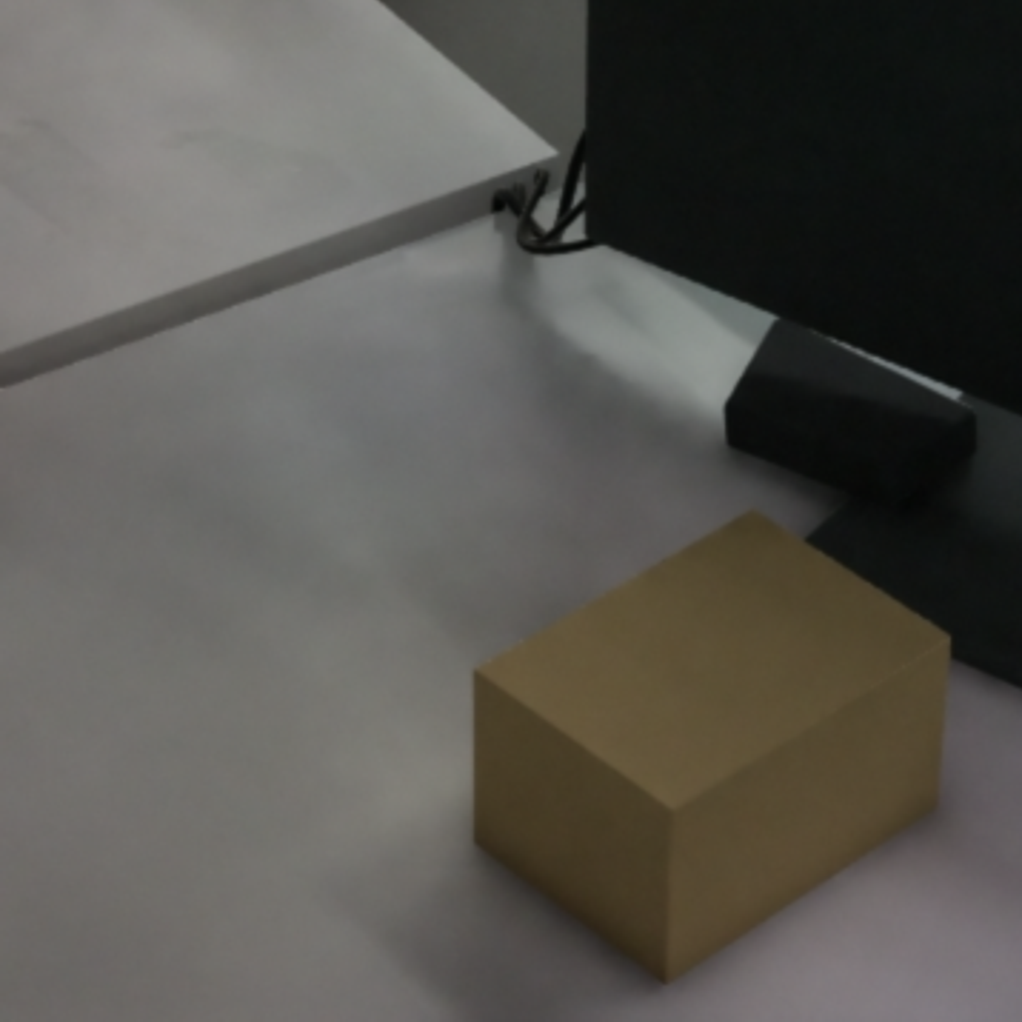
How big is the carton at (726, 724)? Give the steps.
Actual span ≈ 18.3 cm
Opposite edges: (508, 868), (904, 608)
Apparent span = sqrt((904 - 508)^2 + (868 - 608)^2) = 474 px
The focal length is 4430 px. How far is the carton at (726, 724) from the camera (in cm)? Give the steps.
Depth = focal length * actual span / apparent span = 4430 * 18.3 / 474 = 171.0 cm
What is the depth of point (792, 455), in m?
1.922
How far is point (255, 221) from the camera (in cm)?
206.8
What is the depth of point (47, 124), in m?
2.126
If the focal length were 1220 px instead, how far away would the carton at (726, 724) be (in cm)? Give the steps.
Depth = focal length * actual span / apparent span = 1220 * 18.3 / 474 = 47.1 cm
